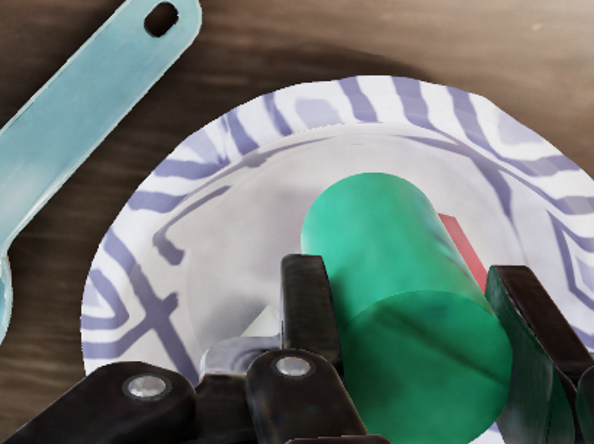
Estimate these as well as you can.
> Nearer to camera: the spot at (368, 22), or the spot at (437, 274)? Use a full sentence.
Of the spot at (437, 274) and the spot at (368, 22), the one nearer the lens is the spot at (437, 274).
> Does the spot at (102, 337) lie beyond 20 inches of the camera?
Nope.
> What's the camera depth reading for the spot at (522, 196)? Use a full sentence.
In camera coordinates, the spot at (522, 196) has a depth of 10.9 inches.
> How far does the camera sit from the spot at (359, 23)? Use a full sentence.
The range from the camera to the spot at (359, 23) is 11.0 inches.
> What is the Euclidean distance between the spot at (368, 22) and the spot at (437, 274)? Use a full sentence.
The distance of the spot at (368, 22) from the spot at (437, 274) is about 5.5 inches.
